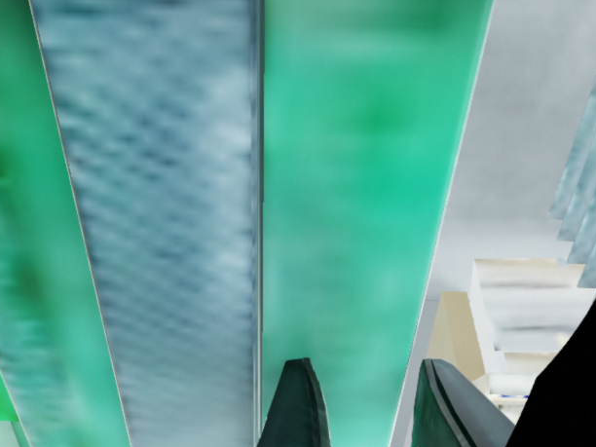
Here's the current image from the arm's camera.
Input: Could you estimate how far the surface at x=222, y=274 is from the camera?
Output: approximately 3.9 inches
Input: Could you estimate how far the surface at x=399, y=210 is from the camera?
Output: approximately 3.5 inches
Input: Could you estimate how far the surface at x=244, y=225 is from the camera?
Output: approximately 3.7 inches
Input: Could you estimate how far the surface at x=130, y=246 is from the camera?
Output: approximately 3.8 inches
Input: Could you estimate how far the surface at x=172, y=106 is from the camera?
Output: approximately 3.2 inches
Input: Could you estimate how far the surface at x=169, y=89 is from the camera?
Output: approximately 3.1 inches
